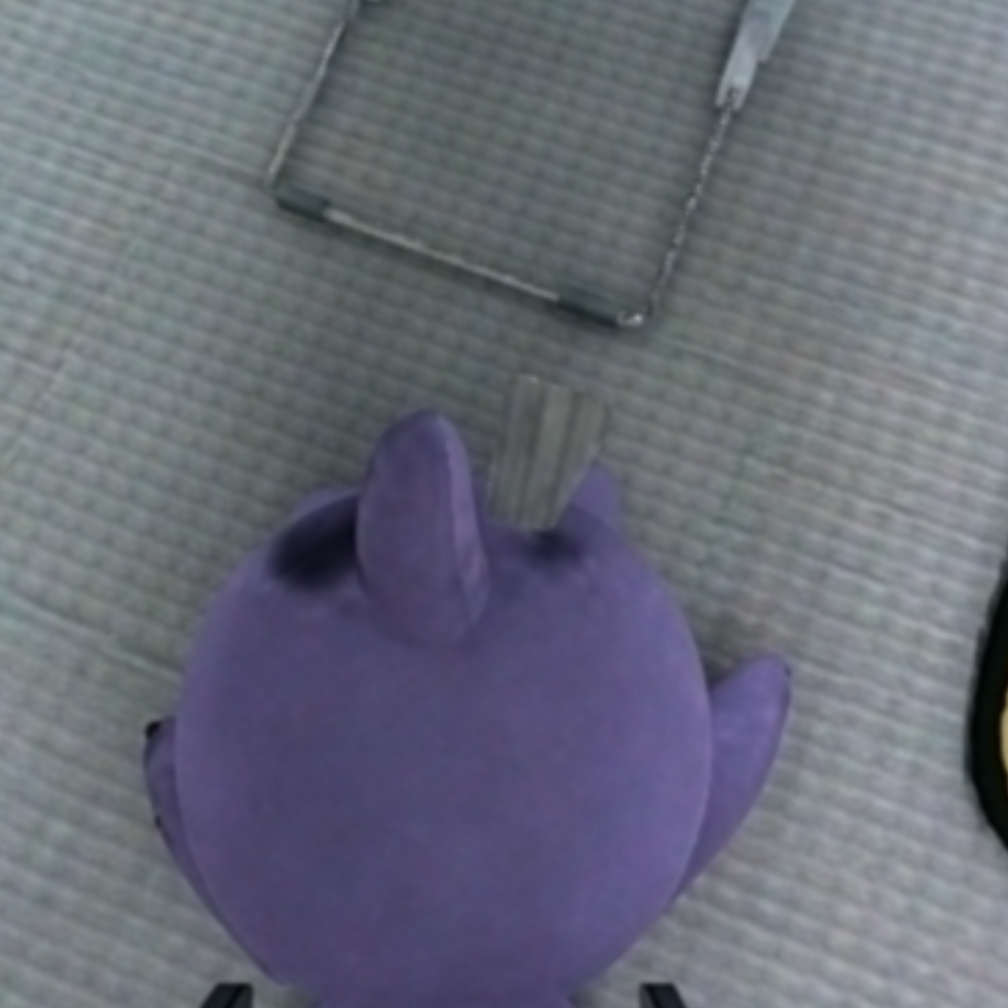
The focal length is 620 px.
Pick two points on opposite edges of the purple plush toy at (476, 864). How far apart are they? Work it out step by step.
Actual size: about 12.6 cm
Opposite edges: (143, 770), (657, 916)
Apparent size = sqrt((657 - 143)^2 + (916 - 770)^2) = 534 px
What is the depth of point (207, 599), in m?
0.20
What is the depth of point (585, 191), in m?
0.22
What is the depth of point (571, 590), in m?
0.12
